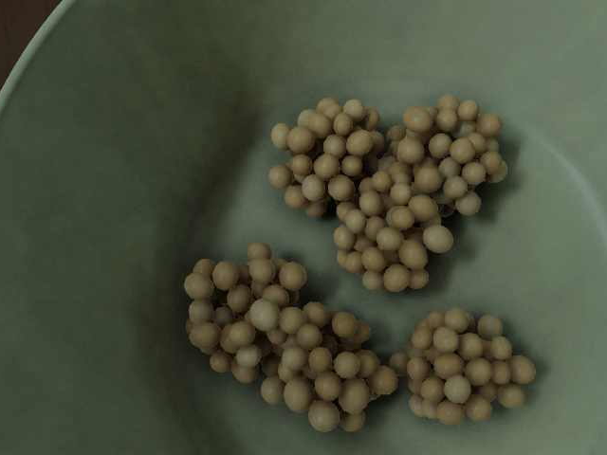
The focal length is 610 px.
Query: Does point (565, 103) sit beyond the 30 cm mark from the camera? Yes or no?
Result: no
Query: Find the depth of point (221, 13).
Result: That's 14.1 cm.
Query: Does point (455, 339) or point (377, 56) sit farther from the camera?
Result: My answer is point (377, 56).
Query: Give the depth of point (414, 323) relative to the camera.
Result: Looks like 15.8 cm.
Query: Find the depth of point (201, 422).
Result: Depth: 15.0 cm.
